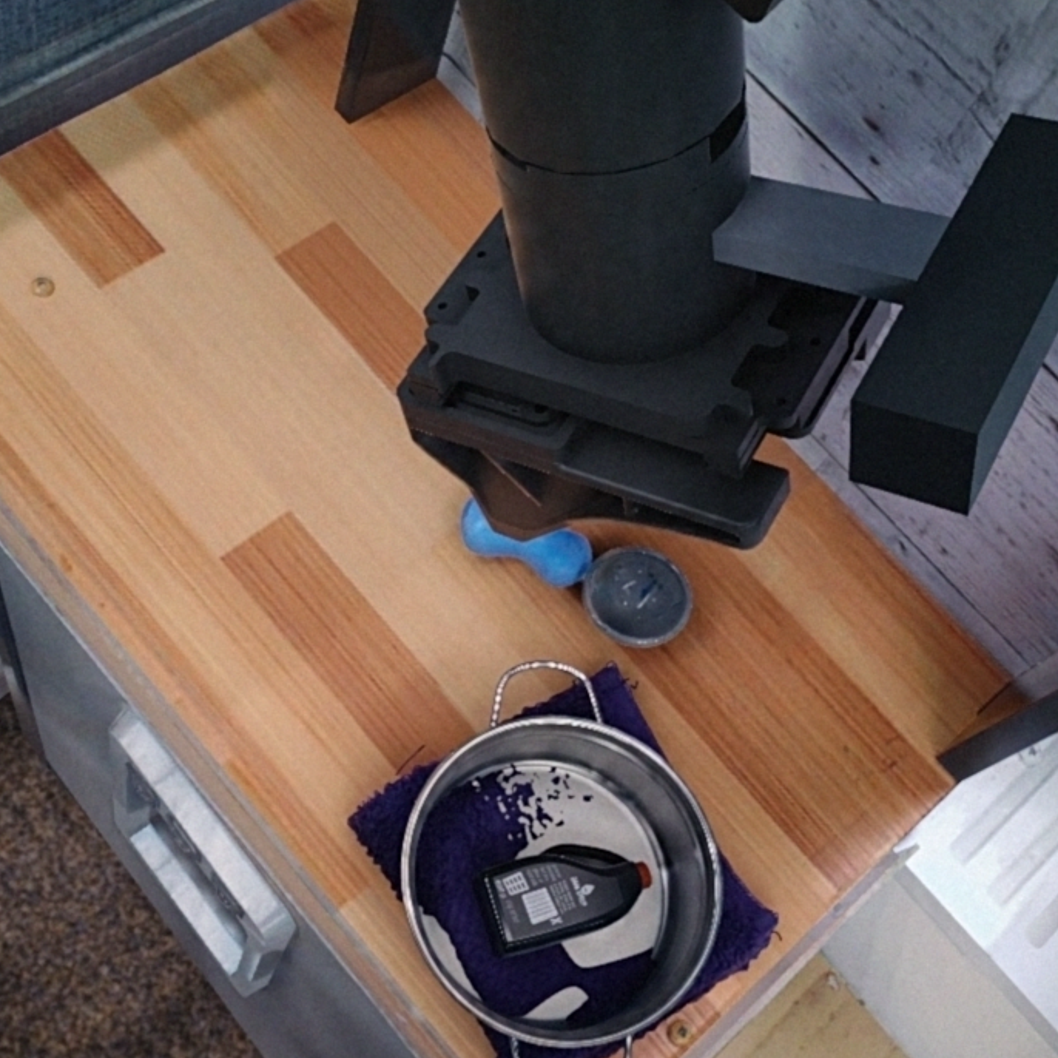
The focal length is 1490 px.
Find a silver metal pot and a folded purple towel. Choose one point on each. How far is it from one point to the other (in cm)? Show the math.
Silver metal pot: at (690, 909), depth ~ 44.8 cm
Folded purple towel: at (457, 842), depth ~ 45.4 cm
Offset in the image plane ~ 7.3 cm
Depth offset = 45.4 - 44.8 = 0.6 cm
Distance = sqrt(offset in the image plane**2 + depth offset**2) = sqrt(7.3**2 + 0.6**2) = 7.3 cm
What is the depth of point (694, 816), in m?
0.447
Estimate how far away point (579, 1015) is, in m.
0.444
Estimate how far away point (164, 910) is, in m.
0.881
